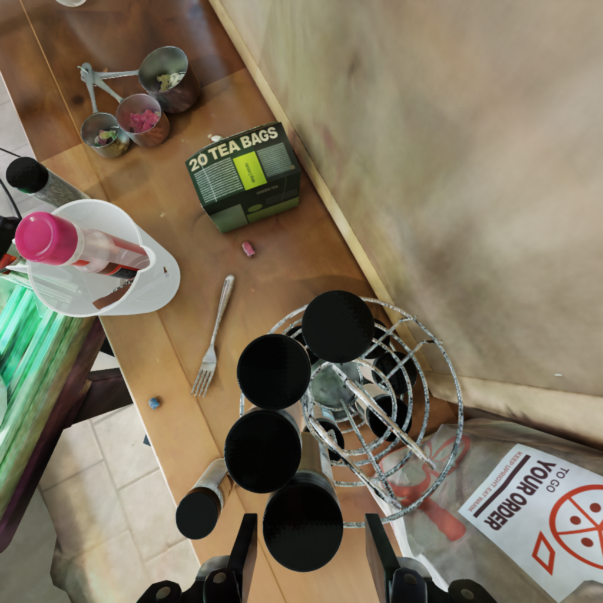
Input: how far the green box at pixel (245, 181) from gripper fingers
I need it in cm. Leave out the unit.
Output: 35.0
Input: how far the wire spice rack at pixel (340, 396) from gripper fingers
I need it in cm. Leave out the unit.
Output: 22.8
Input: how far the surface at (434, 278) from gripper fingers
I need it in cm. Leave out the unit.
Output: 21.6
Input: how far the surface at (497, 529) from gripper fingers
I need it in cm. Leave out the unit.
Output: 11.5
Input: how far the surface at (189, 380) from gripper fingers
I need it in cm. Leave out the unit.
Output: 29.4
